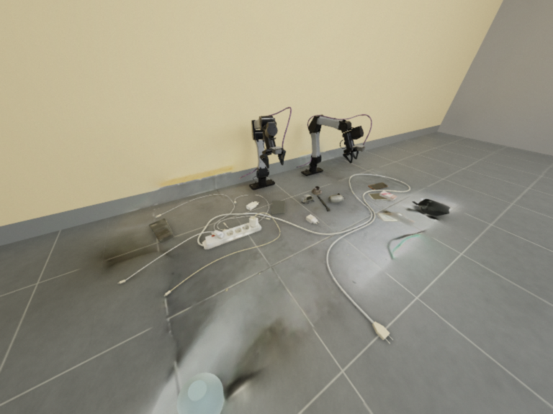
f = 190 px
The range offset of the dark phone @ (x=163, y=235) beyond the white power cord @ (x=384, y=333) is 0.352 metres.
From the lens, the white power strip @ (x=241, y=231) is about 1.026 metres away.
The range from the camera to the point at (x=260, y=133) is 1.266 metres.
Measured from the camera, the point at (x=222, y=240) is 0.973 metres away.
